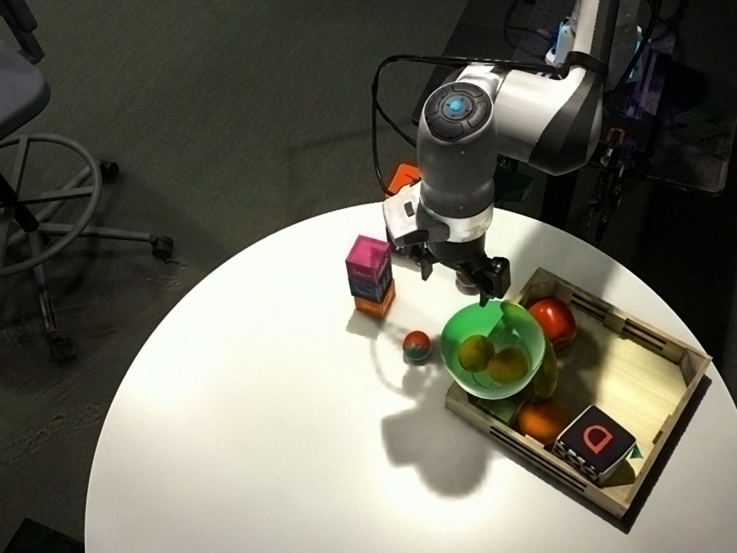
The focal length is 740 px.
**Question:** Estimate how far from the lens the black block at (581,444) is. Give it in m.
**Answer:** 1.03 m

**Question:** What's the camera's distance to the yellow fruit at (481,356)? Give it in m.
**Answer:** 1.10 m

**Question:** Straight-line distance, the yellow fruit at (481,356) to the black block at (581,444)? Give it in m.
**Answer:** 0.19 m

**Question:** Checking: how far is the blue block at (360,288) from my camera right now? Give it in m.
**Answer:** 1.20 m

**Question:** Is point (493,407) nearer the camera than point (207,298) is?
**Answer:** Yes

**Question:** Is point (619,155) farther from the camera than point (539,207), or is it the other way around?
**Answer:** Point (539,207)

